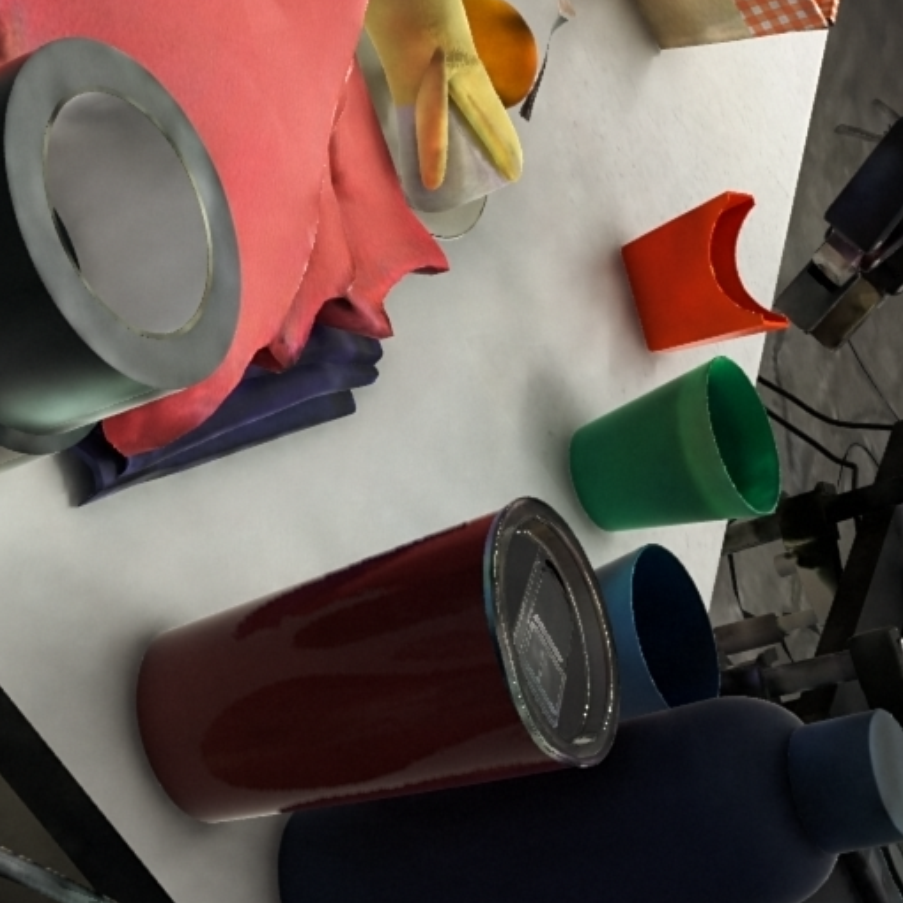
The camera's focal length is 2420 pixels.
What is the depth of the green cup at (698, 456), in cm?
121.6
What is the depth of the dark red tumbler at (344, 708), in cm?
80.3
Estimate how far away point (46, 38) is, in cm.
83.4
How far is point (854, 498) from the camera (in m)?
1.690
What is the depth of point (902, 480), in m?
1.670
